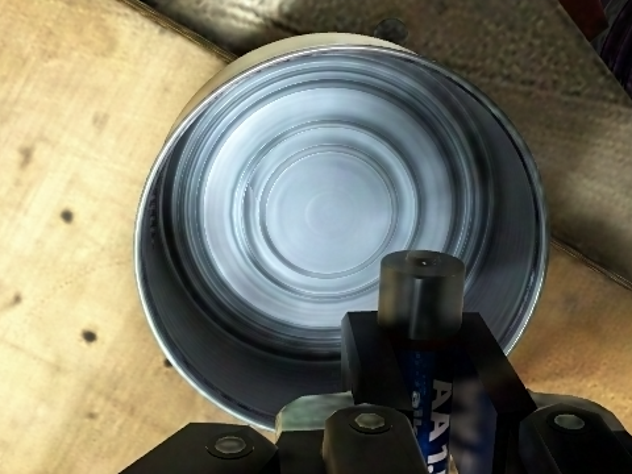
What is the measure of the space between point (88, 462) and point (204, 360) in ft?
0.18

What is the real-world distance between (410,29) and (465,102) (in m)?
0.03

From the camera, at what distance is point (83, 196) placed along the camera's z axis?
226mm

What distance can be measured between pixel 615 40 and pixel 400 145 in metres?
0.63

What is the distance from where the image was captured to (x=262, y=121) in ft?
0.73

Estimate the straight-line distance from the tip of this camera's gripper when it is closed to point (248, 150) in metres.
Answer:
0.07

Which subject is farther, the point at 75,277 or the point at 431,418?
the point at 75,277

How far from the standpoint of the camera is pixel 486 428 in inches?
5.57

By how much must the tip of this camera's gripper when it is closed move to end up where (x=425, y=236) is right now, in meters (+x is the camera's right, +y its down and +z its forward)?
(0.010, -0.023, 0.061)

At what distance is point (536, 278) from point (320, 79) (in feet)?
0.21

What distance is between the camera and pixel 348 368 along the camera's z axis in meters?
0.16

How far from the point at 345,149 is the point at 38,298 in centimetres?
8.2

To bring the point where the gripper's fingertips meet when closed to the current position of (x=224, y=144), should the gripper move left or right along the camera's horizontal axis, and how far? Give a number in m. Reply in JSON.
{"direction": "left", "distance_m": 0.038}

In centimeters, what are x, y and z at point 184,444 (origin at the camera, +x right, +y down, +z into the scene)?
(-1.6, 2.6, 12.0)

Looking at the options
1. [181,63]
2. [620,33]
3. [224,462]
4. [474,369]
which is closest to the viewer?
[224,462]

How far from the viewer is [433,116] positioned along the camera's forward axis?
227mm

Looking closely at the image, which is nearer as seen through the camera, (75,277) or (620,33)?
(75,277)

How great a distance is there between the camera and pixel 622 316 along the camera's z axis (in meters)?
0.25

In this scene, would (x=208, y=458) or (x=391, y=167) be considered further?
(x=391, y=167)

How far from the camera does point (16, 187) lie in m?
0.23

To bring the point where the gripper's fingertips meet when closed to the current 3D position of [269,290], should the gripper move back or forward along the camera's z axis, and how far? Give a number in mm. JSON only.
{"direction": "forward", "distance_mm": 62}

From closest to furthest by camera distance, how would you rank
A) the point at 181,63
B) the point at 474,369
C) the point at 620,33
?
1. the point at 474,369
2. the point at 181,63
3. the point at 620,33

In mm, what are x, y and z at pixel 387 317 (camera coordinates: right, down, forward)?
(12, 13, 160)

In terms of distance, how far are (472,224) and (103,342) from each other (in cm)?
9.5

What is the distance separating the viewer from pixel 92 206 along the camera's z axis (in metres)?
0.23

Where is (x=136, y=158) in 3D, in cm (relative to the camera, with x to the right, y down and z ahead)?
(-4.2, -1.8, 22.4)

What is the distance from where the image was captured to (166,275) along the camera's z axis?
0.734ft
